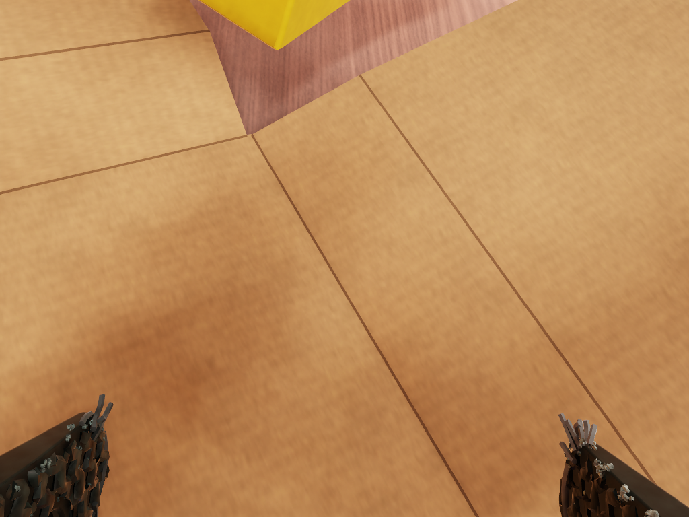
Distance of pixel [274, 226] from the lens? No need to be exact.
22 cm, roughly.
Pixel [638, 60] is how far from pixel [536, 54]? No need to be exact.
Around 4 cm, point to point.
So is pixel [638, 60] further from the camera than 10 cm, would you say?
yep
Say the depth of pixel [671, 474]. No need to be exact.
Depth: 18 cm.
